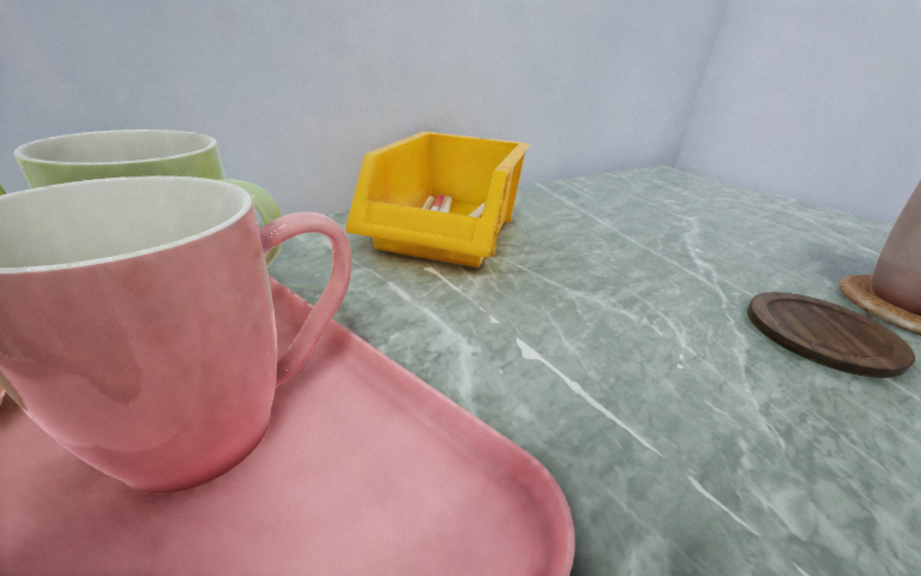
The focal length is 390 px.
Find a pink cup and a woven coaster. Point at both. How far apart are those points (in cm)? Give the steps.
Pink cup: pixel (145, 348), depth ≈ 11.0 cm
Woven coaster: pixel (892, 313), depth ≈ 29.7 cm
Gap across the image ≈ 41.6 cm
Depth gap = 29.7 - 11.0 = 18.7 cm
Straight-line distance = sqrt(gap across the image^2 + depth gap^2) = sqrt(41.6^2 + 18.7^2) = 45.6 cm
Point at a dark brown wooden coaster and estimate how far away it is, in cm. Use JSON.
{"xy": [882, 347], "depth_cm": 25.8}
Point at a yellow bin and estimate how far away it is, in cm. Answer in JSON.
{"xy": [395, 229], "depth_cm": 31.3}
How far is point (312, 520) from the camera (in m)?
0.15
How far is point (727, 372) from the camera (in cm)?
23.8
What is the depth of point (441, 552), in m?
0.14
